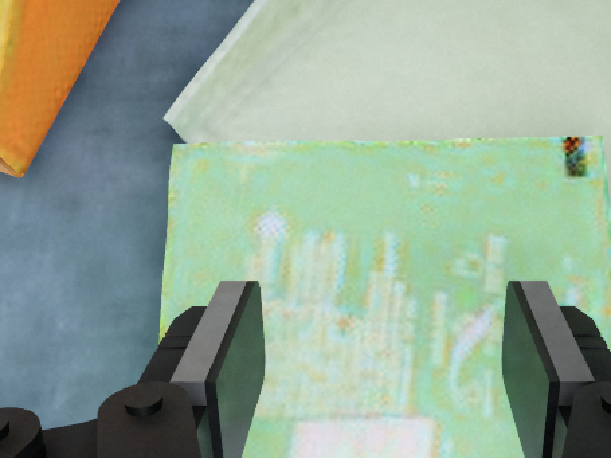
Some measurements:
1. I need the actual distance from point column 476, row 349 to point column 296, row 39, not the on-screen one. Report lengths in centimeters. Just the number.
8.7
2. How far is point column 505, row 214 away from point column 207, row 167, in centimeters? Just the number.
6.9
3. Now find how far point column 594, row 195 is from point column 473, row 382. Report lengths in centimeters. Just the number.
5.1
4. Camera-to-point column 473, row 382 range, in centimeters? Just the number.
15.2
